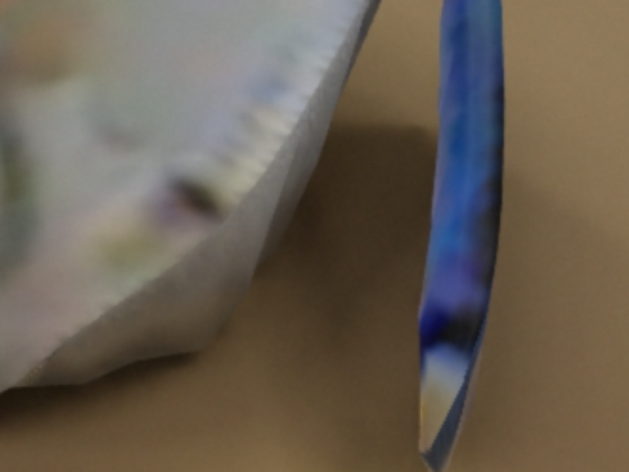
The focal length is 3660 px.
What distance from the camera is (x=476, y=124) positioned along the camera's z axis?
0.542 metres

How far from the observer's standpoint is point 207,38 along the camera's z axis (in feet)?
1.846

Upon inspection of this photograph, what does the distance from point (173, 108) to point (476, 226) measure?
5.5 centimetres

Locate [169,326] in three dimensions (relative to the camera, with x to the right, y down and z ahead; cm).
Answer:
(-2.2, 1.4, 55.3)

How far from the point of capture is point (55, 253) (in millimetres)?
547

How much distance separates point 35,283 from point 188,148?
0.101 ft

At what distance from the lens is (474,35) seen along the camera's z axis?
21.71 inches

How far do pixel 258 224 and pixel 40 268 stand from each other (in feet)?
0.111

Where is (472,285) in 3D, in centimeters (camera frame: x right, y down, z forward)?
(2.3, 0.7, 52.5)

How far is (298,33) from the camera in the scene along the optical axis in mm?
560

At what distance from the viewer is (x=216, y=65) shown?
559 mm

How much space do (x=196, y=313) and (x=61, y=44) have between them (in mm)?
52

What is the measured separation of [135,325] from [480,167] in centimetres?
5.7

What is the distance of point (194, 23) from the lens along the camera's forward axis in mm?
566

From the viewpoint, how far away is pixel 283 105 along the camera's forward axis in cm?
55.1

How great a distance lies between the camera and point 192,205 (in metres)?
0.543

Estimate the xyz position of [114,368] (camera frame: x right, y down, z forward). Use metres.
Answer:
(-0.030, 0.020, 0.557)
